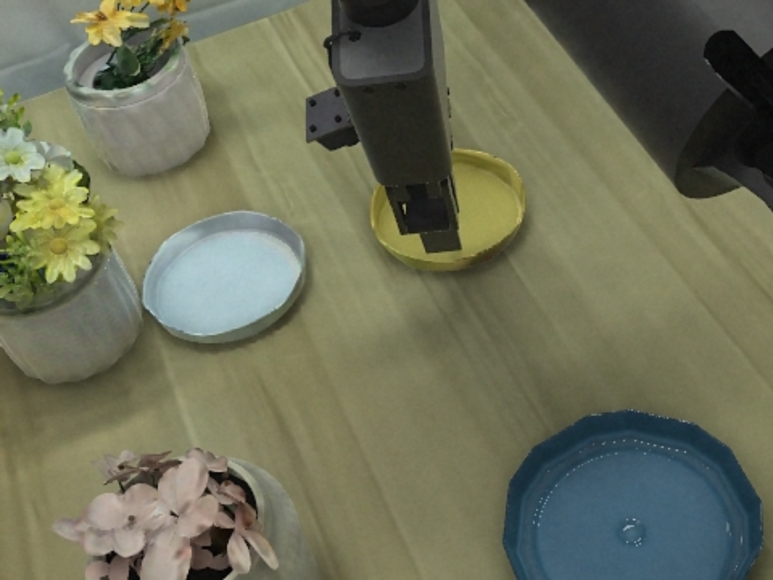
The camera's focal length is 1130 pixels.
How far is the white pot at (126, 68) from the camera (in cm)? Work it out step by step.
True size: about 9.0 cm
Edges: (67, 97), (196, 76)
Size in pixels = sqrt((196 - 67)^2 + (97 - 76)^2) = 131 px
Distance from the camera = focal length * true size / size in pixels = 1130 * 9.0 / 131 = 77.6 cm
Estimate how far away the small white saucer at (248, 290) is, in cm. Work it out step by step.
True size: about 11.3 cm
Edges: (143, 277), (304, 277)
Size in pixels = 304 - 143 = 161 px
Distance from the camera = focal length * true size / size in pixels = 1130 * 11.3 / 161 = 79.3 cm
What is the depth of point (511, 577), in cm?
61.1
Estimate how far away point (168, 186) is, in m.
0.837
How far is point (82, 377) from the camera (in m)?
0.721
